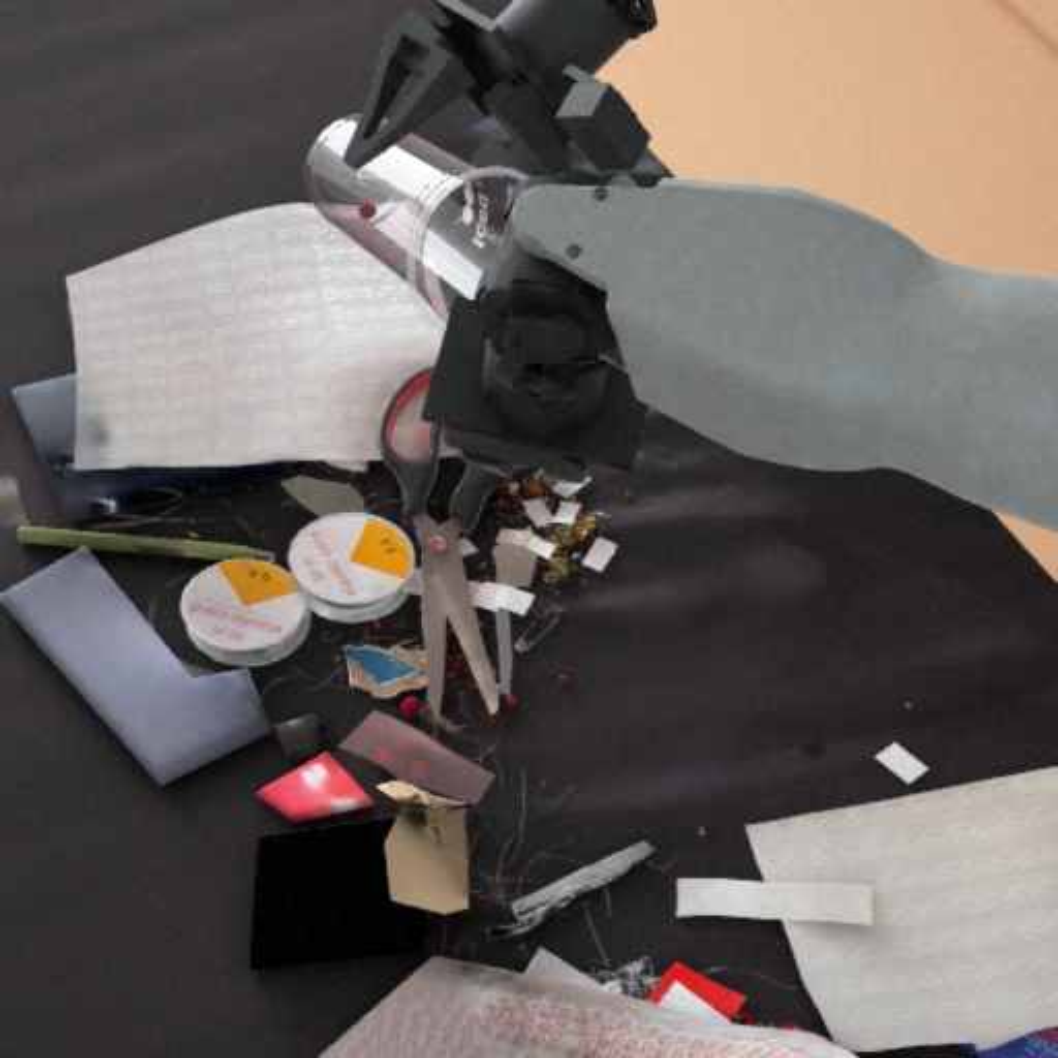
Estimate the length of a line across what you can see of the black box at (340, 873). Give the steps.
True size ≈ 10.1 cm
Edge pixels: (254, 884), (466, 859)
Size in pixels = √((466 - 254)² + (884 - 859)²) = 213 px
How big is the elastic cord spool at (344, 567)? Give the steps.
True size ≈ 6.3 cm
Edge pixels: (289, 567), (412, 567)
Size in pixels = 412 - 289 = 123 px
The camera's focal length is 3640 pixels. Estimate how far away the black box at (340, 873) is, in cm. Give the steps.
Distance from the camera = focal length × true size / size in pixels = 3640 × 10.1 / 213 = 172.6 cm
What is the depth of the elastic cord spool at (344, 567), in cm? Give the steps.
Distance from the camera = focal length × true size / size in pixels = 3640 × 6.3 / 123 = 186.4 cm
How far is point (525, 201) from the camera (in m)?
1.57
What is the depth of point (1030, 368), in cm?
148.2
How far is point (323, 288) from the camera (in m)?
2.00
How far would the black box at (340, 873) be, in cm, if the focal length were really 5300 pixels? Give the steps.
Distance from the camera = focal length × true size / size in pixels = 5300 × 10.1 / 213 = 251.3 cm
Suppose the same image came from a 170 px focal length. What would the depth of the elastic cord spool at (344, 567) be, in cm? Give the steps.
Distance from the camera = focal length × true size / size in pixels = 170 × 6.3 / 123 = 8.7 cm
